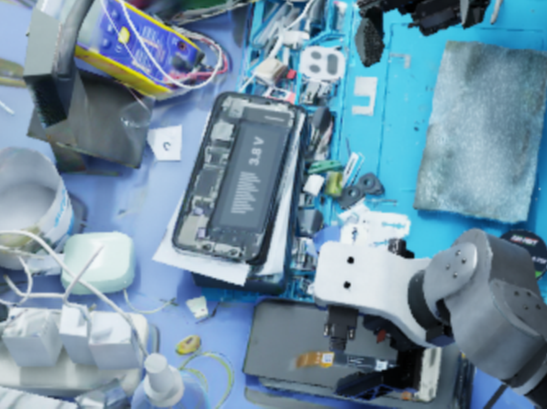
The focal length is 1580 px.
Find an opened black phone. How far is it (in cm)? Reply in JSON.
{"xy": [213, 203], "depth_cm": 130.0}
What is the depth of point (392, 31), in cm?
145.1
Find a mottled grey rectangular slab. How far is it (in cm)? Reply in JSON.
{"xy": [477, 162], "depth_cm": 136.6}
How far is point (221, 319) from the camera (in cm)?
129.5
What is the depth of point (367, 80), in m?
1.419
